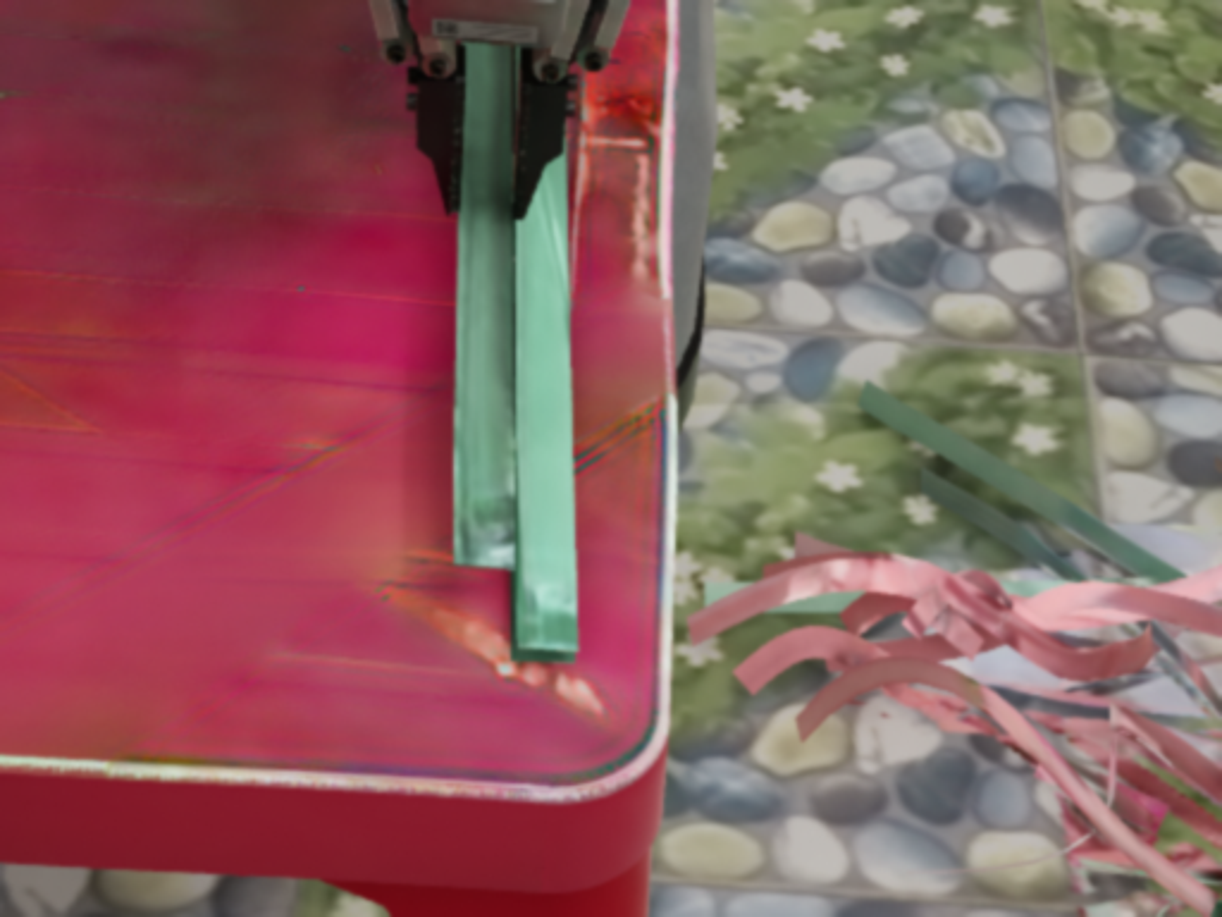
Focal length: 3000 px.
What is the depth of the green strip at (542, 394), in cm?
94.4
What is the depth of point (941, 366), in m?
1.687
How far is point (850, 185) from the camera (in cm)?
180.0
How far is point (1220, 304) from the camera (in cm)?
174.3
